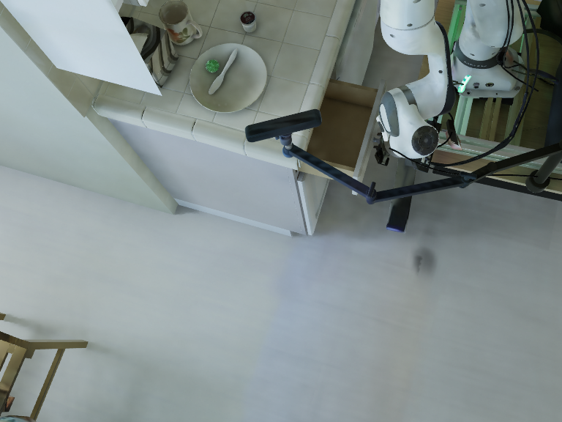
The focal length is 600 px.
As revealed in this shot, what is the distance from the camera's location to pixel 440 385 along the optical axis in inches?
89.12

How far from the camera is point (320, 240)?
8.126 feet

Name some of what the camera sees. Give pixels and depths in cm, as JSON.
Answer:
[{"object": "coffee pod", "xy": [251, 23], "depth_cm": 167.5}, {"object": "plate", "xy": [244, 77], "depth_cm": 166.8}, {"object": "mug", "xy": [184, 26], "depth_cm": 165.6}, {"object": "white plastic knife", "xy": [214, 86], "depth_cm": 166.0}]

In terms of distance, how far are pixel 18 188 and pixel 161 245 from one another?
2.386 ft

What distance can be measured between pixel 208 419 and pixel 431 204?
1239 mm

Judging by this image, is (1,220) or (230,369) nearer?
(230,369)

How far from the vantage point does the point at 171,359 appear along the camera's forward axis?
2.39 m

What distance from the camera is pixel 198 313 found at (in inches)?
95.95

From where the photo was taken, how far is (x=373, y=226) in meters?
2.47

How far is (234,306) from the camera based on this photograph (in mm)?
2430

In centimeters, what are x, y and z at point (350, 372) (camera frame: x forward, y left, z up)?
(230.9, -27.0, -62.2)

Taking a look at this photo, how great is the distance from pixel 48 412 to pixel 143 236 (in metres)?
0.79

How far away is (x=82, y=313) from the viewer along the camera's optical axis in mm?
2485

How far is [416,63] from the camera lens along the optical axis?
8.776 feet

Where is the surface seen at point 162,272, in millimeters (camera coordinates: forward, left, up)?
(2504, 494, -255)

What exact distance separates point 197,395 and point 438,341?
0.96 meters

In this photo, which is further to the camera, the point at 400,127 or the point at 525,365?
the point at 525,365

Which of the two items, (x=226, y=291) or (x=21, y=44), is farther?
(x=226, y=291)
